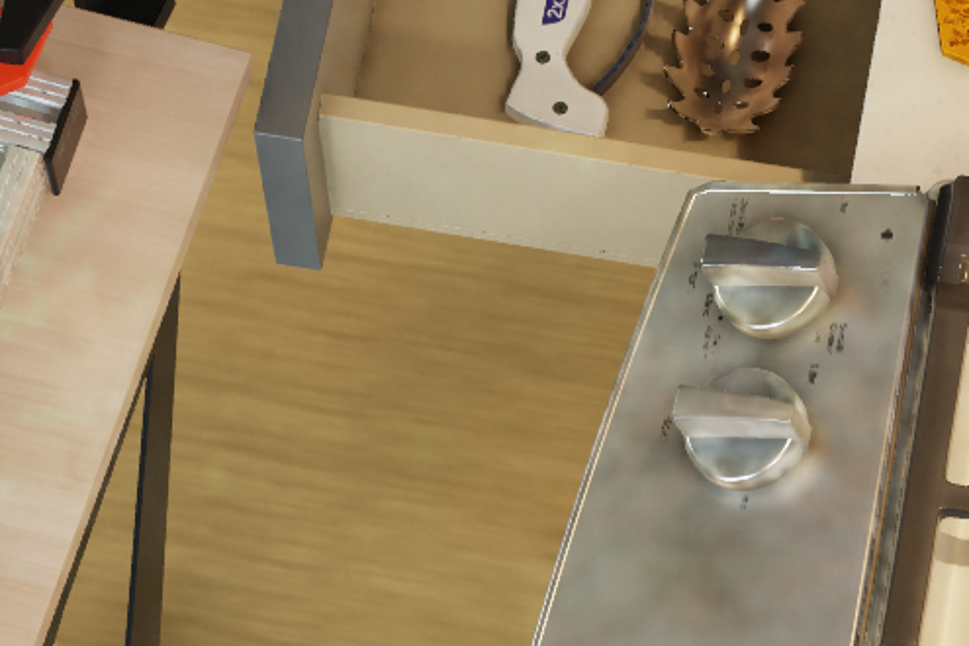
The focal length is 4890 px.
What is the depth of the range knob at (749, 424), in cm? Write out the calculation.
True size: about 5.3 cm
Opposite edges: (687, 452), (802, 401)
Size in pixels = sqrt((802 - 687)^2 + (452 - 401)^2) = 126 px
Depth = focal length * true size / size in pixels = 4890 * 5.3 / 126 = 205.7 cm
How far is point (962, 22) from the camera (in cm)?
214.5
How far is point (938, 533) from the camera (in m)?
2.082
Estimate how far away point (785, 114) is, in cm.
233.9
